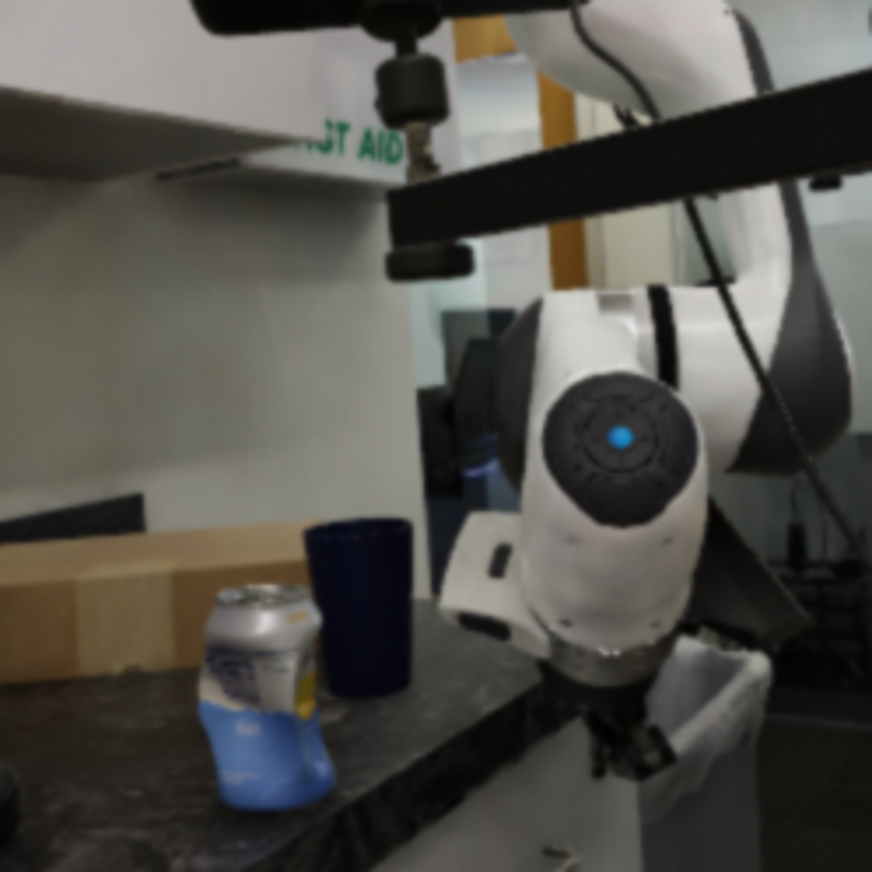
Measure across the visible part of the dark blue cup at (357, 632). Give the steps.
Physical span: about 13.6 cm
Edges: (357, 519), (357, 700)
Span in the image = 700 - 519 = 181 px
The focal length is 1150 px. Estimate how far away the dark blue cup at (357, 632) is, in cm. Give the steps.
Depth = focal length * physical span / span in the image = 1150 * 13.6 / 181 = 86.4 cm
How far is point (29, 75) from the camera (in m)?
0.839
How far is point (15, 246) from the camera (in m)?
1.208
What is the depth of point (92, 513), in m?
1.256
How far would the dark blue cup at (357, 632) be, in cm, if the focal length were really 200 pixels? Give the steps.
Depth = focal length * physical span / span in the image = 200 * 13.6 / 181 = 15.0 cm
